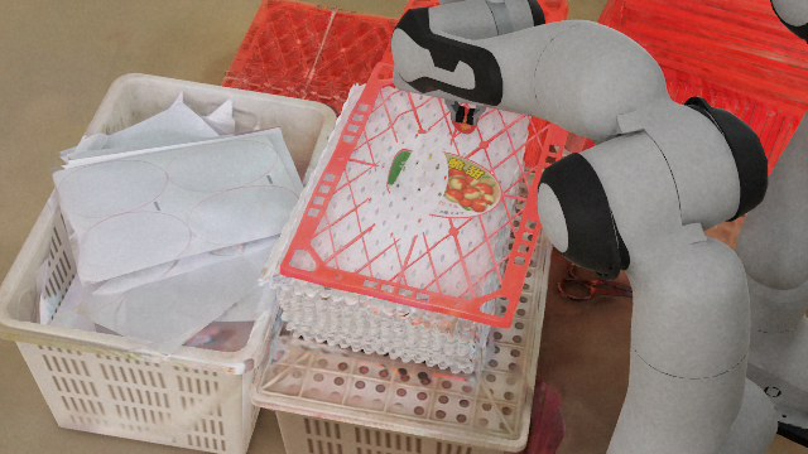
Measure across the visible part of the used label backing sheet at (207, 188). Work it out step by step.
True size ≈ 34.1 cm
Opposite edges: (65, 227), (293, 166)
Size in the image = sqrt((293 - 65)^2 + (227 - 166)^2) = 236 px
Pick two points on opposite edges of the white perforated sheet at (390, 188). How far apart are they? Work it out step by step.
True size ≈ 13.0 cm
Opposite edges: (354, 198), (448, 174)
Size in the image = sqrt((448 - 354)^2 + (198 - 174)^2) = 97 px
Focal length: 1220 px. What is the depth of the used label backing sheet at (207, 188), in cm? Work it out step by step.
Distance from the camera = focal length * true size / size in the image = 1220 * 34.1 / 236 = 176.3 cm
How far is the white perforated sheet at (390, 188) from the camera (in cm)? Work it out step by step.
Distance from the camera = focal length * true size / size in the image = 1220 * 13.0 / 97 = 163.5 cm
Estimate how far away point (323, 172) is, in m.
1.619
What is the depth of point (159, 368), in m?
1.660
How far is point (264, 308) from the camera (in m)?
1.651
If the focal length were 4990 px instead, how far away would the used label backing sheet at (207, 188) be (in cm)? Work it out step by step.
Distance from the camera = focal length * true size / size in the image = 4990 * 34.1 / 236 = 721.0 cm
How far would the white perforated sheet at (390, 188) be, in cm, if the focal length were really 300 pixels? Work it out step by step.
Distance from the camera = focal length * true size / size in the image = 300 * 13.0 / 97 = 40.2 cm
